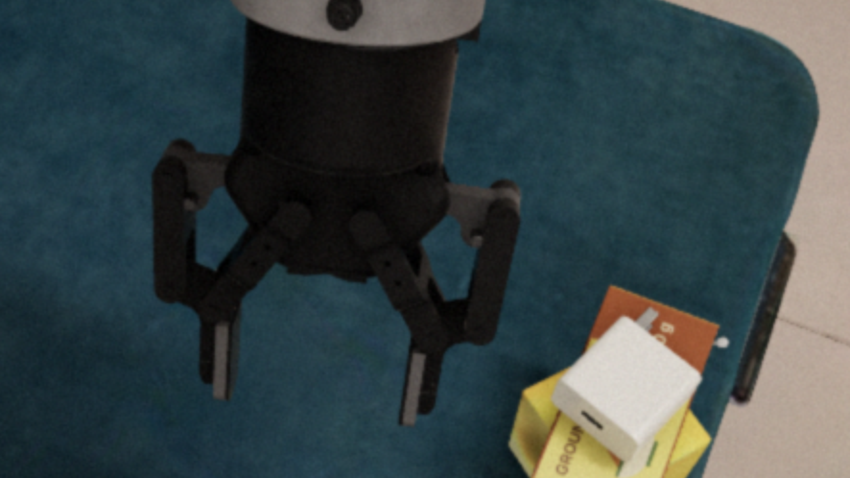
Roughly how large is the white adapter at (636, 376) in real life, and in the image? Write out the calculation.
Physical size ~ 5.6 cm
Endpoints: (584, 429), (666, 347)
Apparent size = sqrt((666 - 584)**2 + (429 - 347)**2) = 116 px
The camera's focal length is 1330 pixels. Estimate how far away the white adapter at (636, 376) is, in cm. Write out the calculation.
Distance = focal length * physical size / apparent size = 1330 * 5.6 / 116 = 64.2 cm
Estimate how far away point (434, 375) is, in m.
0.529
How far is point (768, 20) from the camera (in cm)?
171.4
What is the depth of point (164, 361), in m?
0.785
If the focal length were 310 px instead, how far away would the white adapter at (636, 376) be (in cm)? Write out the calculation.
Distance = focal length * physical size / apparent size = 310 * 5.6 / 116 = 15.0 cm
